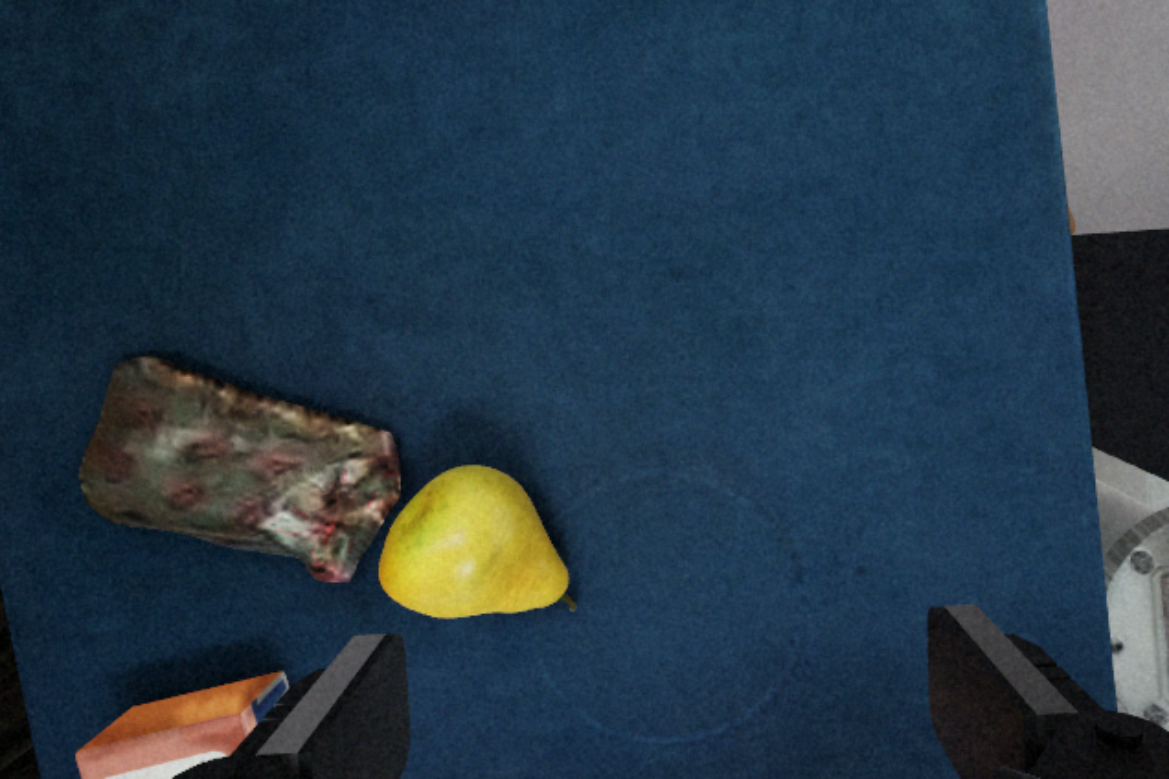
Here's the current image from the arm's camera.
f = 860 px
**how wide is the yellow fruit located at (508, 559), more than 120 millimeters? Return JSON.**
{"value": false}

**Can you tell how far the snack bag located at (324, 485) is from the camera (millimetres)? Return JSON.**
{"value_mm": 444}

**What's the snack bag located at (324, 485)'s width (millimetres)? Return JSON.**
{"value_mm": 84}

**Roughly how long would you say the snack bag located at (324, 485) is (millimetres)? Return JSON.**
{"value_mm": 162}

